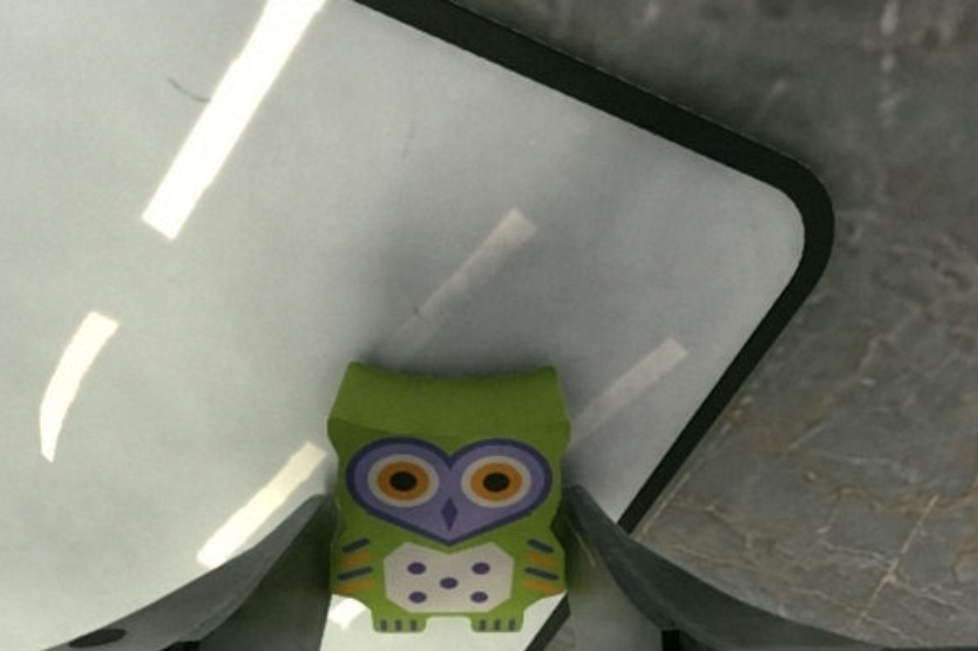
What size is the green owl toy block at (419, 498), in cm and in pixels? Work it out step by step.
True size ≈ 4.8 cm
Edge pixels: (335, 496), (558, 502)
Apparent size = √((558 - 335)² + (502 - 496)²) = 223 px
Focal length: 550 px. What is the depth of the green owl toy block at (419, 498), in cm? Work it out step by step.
Distance = focal length × true size / apparent size = 550 × 4.8 / 223 = 11.8 cm
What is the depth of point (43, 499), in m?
0.150
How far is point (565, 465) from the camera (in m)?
0.146
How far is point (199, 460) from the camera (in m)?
0.143
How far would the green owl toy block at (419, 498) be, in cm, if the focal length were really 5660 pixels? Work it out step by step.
Distance = focal length × true size / apparent size = 5660 × 4.8 / 223 = 121.8 cm
